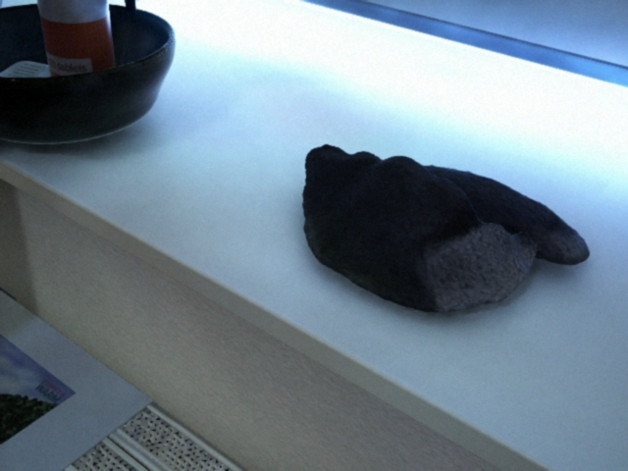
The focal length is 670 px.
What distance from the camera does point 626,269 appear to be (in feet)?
1.34

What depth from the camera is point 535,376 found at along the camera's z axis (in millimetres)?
331

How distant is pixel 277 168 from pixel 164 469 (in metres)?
0.23

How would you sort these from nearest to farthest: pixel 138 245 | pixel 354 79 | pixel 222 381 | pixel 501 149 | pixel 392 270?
pixel 392 270 → pixel 138 245 → pixel 222 381 → pixel 501 149 → pixel 354 79

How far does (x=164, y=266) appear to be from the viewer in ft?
1.34

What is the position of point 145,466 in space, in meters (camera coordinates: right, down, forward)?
(-0.119, 0.163, 0.476)

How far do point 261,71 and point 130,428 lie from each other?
35.2 cm

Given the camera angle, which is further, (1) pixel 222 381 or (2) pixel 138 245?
(1) pixel 222 381

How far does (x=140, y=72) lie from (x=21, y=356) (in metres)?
0.26

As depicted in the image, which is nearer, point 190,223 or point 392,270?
point 392,270

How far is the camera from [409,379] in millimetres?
326

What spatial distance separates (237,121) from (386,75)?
181 mm

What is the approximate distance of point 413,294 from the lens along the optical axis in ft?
1.18

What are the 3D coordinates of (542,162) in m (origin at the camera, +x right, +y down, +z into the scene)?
(0.177, -0.057, 0.522)

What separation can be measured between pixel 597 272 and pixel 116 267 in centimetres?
31.5

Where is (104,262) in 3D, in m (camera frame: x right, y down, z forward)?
(-0.149, 0.019, 0.478)

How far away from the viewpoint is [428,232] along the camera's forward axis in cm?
36.1

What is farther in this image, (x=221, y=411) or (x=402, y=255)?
(x=221, y=411)

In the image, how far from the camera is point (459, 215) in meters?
0.36

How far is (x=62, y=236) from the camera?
0.50 m

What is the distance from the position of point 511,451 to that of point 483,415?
0.02 metres

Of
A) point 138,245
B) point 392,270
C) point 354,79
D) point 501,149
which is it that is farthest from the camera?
point 354,79

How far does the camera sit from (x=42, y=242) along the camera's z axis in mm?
528
